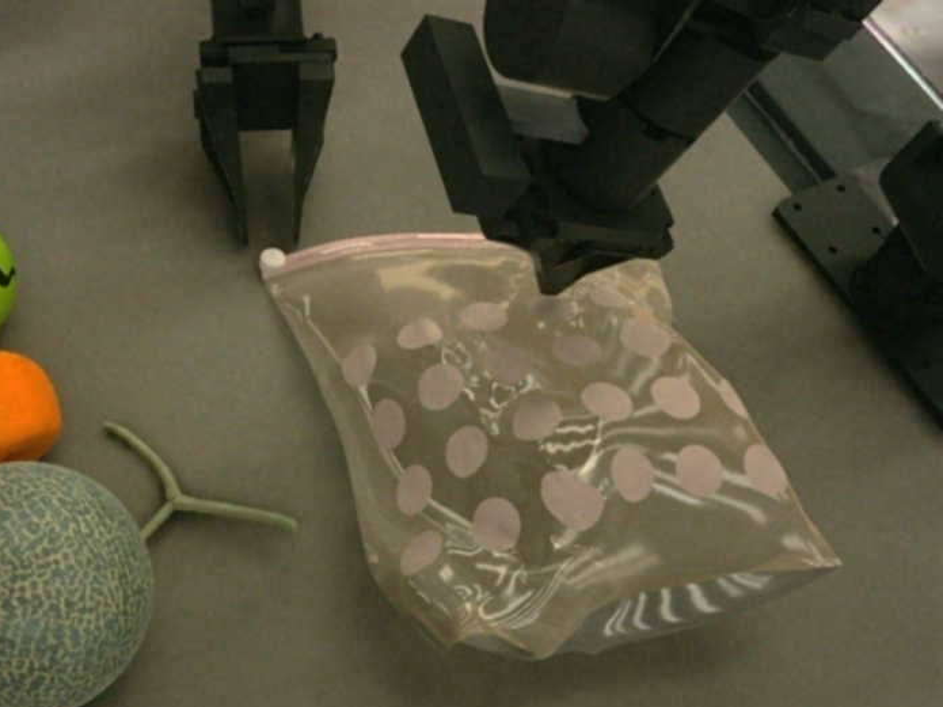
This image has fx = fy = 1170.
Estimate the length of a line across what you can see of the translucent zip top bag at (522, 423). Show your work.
Actual span ≈ 20.1 cm
Edges: (352, 486), (702, 358)
Span in the image = sqrt((702 - 352)^2 + (486 - 358)^2) = 373 px
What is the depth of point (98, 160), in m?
0.780
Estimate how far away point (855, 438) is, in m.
0.741
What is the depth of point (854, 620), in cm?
68.1
